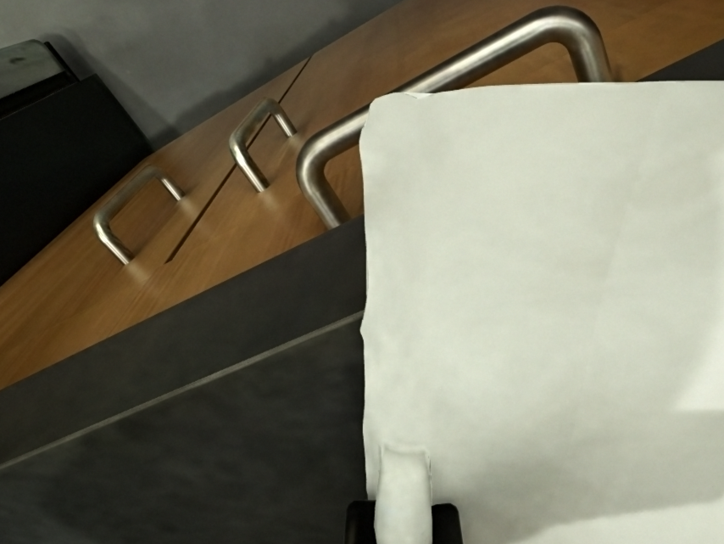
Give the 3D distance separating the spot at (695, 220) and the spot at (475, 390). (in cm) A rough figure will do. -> Close to 4 centimeters.
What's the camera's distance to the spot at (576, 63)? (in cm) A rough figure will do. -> It's 15 centimeters away.
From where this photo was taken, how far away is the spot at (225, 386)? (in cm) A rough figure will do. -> Roughly 10 centimeters from the viewpoint.
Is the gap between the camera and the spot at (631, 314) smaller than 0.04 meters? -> No
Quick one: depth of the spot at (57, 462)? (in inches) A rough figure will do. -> The spot at (57, 462) sits about 4 inches away.
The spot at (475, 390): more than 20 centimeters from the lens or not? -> No
